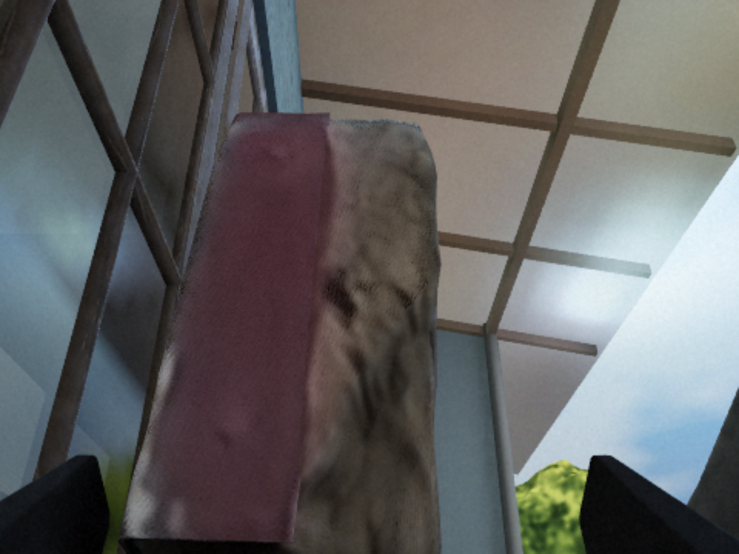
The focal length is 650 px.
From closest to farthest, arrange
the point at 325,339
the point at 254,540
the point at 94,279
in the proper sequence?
the point at 254,540 → the point at 325,339 → the point at 94,279

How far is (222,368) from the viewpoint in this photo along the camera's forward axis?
0.328 feet

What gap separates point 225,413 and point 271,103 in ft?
5.830

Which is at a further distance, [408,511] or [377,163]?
[377,163]

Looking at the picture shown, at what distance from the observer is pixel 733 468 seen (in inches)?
17.76

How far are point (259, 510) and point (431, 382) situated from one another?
1.67 inches

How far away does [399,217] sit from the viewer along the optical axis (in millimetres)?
121

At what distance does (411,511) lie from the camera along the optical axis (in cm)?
10.7

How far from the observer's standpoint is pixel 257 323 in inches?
4.13

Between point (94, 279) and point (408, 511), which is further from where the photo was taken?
point (94, 279)

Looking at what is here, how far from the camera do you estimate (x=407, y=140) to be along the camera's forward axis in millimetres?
140

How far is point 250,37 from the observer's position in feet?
4.877

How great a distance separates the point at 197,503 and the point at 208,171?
3.306 ft

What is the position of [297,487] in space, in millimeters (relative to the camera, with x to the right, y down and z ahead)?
(-10, 28, 88)

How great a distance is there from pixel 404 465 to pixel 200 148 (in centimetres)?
96.3

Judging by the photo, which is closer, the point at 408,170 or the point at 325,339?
the point at 325,339

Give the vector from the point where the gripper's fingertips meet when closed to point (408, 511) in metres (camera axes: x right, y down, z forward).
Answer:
(0.010, 0.005, 0.003)

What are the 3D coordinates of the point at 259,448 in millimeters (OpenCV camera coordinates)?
(-15, 24, 91)

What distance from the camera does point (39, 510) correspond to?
0.082 m

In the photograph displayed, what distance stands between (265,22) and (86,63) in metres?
1.090

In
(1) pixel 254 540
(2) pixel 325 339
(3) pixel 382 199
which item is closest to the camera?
(1) pixel 254 540

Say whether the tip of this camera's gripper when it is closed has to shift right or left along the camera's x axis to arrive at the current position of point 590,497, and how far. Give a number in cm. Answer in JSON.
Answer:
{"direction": "right", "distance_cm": 3.8}

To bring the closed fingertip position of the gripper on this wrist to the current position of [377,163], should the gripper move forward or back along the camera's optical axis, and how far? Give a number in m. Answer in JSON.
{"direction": "forward", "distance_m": 0.027}

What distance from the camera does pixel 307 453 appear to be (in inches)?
3.58

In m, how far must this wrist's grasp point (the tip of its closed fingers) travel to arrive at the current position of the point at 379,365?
0.020

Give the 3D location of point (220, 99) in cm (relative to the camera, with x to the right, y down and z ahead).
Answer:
(-26.1, -31.2, 114.7)

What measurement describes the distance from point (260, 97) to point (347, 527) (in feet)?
5.373
